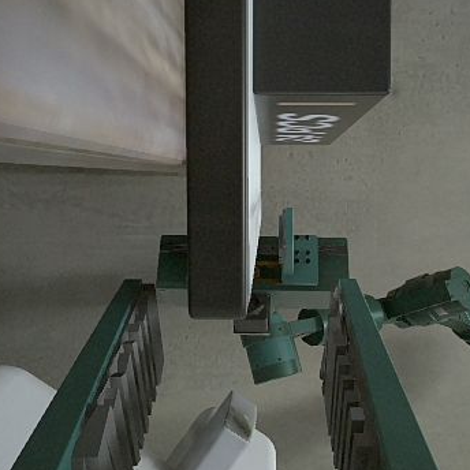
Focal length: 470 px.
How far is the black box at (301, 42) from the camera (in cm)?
13.4
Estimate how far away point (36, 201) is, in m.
1.015
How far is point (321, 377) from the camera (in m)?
0.110
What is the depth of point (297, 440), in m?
1.059
